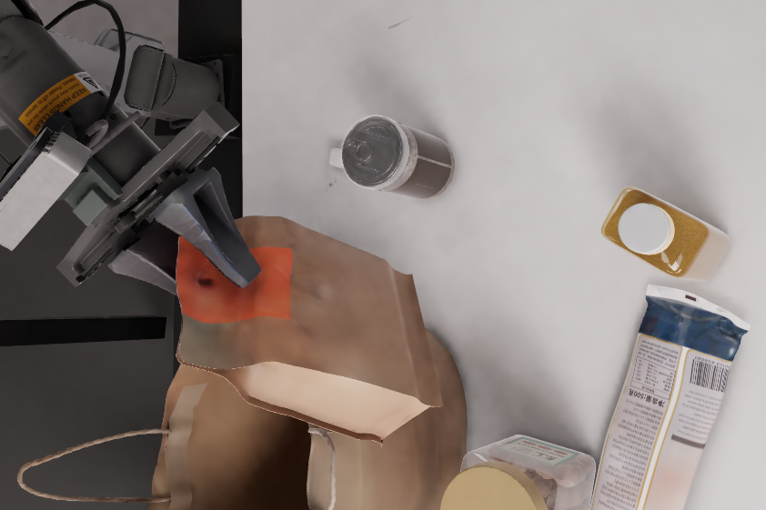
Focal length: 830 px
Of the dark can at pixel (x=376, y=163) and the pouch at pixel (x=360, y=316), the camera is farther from the dark can.
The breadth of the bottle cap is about 4.5 cm.
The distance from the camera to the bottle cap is 67.4 cm.
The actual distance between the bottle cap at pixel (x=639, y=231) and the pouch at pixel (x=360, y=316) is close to 25.7 cm.
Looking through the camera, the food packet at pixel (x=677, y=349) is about 77.1 cm away.
